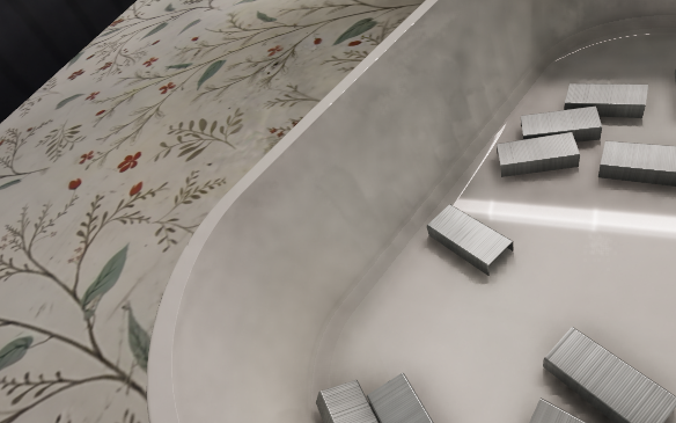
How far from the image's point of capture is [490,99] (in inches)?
7.01

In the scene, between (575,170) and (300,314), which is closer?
(300,314)

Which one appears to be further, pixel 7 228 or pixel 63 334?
pixel 7 228

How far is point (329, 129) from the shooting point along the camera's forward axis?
12.2cm

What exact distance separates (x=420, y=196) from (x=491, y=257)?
1.41 inches

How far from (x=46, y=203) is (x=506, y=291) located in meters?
0.273

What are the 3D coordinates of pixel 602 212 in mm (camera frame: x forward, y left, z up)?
(145, -88, 0)

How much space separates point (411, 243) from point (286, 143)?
68 mm

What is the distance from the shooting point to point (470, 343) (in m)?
0.131

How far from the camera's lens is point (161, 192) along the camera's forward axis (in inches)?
9.37

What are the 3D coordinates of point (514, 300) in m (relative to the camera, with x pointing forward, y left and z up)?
(0.135, -0.055, -0.028)

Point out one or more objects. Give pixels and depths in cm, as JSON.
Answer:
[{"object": "grey staples", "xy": [612, 102], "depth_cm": 16.4}]

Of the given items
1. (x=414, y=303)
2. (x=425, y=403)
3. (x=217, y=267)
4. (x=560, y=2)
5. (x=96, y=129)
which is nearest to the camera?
(x=217, y=267)

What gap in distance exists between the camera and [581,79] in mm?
186

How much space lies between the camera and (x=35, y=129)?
350mm

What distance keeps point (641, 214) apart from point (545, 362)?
0.061 metres

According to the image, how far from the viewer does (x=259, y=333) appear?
0.120m

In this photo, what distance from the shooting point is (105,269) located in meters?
0.212
